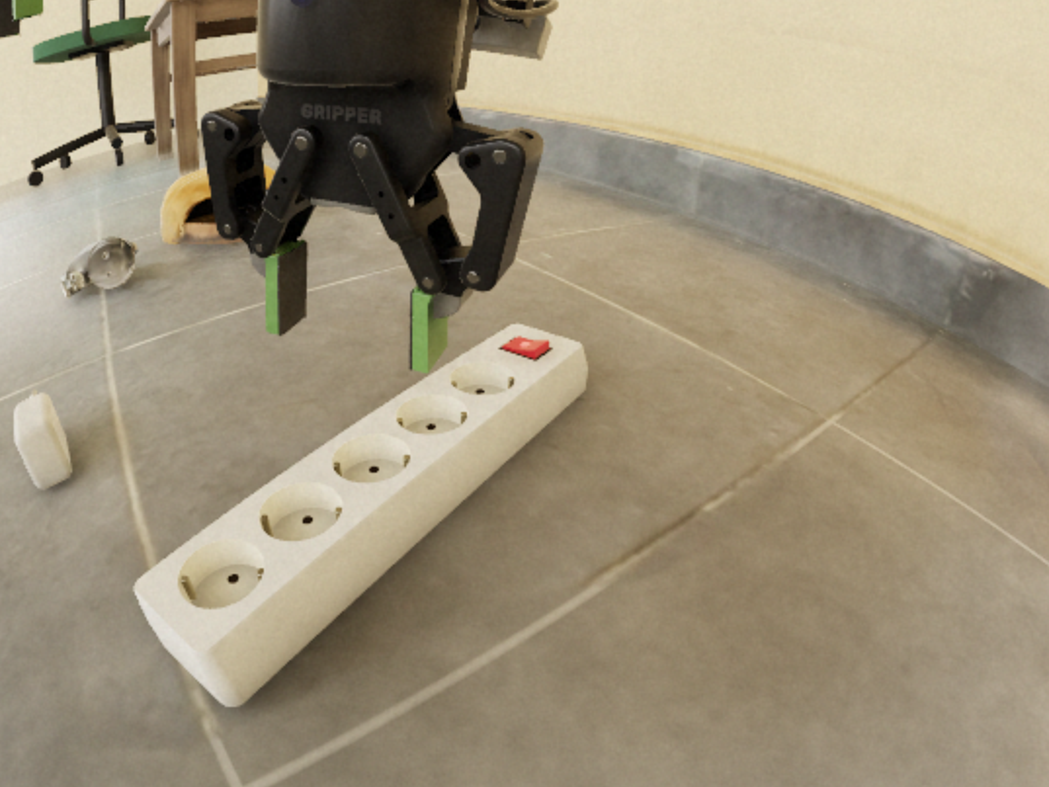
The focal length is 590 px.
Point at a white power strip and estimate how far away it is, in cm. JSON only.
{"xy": [303, 555], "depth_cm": 21.1}
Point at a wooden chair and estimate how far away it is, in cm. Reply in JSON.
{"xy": [190, 8], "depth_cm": 80.3}
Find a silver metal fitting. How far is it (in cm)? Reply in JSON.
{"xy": [108, 262], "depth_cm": 49.8}
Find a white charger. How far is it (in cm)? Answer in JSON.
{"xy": [47, 463], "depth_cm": 26.1}
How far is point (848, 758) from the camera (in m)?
0.188
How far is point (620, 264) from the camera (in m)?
0.597
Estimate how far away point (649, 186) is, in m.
0.846
